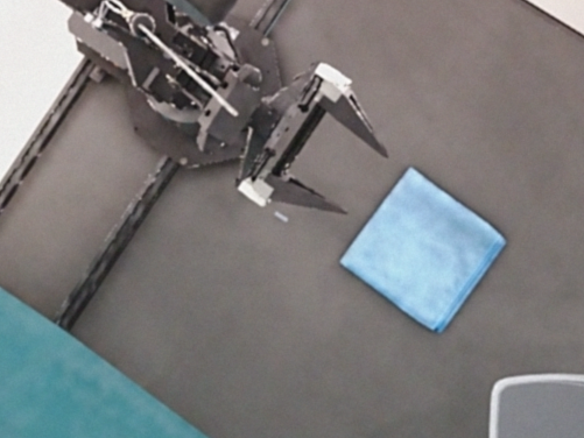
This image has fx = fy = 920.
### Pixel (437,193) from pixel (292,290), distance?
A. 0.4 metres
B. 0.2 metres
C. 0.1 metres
B

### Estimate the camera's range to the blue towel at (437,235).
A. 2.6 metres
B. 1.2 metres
B

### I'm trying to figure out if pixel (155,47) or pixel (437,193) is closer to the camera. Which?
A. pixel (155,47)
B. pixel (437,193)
A

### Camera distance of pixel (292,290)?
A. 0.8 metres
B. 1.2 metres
B

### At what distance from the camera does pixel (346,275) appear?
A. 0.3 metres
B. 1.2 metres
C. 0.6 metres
B

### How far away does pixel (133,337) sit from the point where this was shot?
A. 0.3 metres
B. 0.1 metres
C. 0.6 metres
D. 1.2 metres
D

